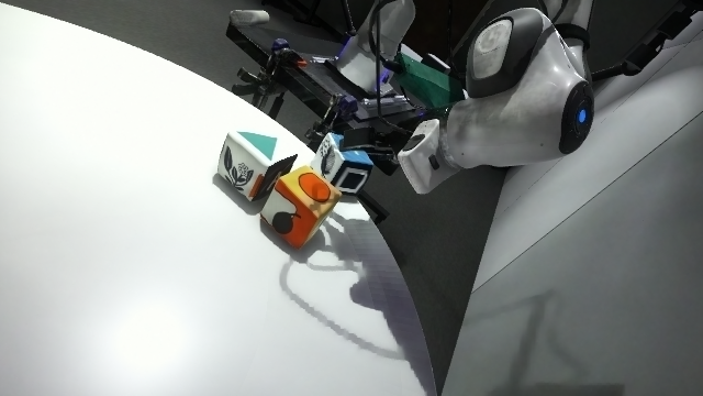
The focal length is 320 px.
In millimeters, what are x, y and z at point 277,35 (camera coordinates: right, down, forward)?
(-228, -498, 999)

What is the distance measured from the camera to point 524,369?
99.3cm

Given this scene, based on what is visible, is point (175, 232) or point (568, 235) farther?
point (568, 235)

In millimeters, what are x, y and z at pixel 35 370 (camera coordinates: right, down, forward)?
(-239, 130, 246)

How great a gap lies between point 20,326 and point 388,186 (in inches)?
88.32

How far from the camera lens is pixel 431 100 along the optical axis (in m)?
0.441

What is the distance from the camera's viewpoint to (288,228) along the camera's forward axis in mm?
455

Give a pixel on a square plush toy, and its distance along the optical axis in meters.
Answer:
(301, 189), 0.443 meters

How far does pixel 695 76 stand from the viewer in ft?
5.153

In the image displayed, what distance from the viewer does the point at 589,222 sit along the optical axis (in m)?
1.357

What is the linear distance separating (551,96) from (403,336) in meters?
0.344

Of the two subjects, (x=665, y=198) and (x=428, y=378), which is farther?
(x=665, y=198)

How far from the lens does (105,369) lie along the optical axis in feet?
0.876

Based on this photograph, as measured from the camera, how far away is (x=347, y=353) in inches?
15.35

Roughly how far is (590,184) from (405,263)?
1033mm

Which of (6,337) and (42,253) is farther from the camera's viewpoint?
(42,253)

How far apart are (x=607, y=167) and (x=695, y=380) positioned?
4.420 feet

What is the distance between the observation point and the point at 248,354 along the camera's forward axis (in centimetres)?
33.2
